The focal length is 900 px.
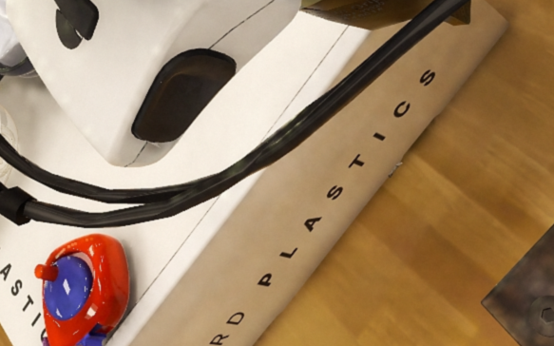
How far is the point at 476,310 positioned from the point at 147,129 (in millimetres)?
321

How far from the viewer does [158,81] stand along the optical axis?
0.209 meters

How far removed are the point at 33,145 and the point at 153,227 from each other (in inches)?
4.75

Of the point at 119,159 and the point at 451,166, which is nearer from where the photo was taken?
the point at 119,159

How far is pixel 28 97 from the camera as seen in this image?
1.892ft

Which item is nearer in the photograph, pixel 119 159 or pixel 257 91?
pixel 119 159

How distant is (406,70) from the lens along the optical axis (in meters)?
0.478

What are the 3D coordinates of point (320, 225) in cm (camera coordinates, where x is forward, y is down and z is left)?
(53.0, 3.1, -2.6)

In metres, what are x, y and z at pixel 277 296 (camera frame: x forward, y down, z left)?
(0.551, 0.075, -0.001)

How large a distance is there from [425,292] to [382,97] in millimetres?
117

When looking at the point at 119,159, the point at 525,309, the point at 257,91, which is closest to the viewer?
the point at 119,159

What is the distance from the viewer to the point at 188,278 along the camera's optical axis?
1.572 feet

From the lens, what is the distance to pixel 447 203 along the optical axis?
519 millimetres

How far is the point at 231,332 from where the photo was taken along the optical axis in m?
0.544

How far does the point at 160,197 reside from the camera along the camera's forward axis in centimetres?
27.0

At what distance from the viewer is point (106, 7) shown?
0.690ft

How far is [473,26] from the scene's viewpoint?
493mm

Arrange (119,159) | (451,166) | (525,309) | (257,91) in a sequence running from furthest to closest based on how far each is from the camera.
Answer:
(451,166)
(257,91)
(525,309)
(119,159)

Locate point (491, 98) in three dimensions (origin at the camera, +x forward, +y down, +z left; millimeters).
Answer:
(516, -43, -123)

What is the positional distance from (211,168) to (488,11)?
175 mm

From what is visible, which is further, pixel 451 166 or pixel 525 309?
pixel 451 166

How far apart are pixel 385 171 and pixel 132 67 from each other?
13.53 inches

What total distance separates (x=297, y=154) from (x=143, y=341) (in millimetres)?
135
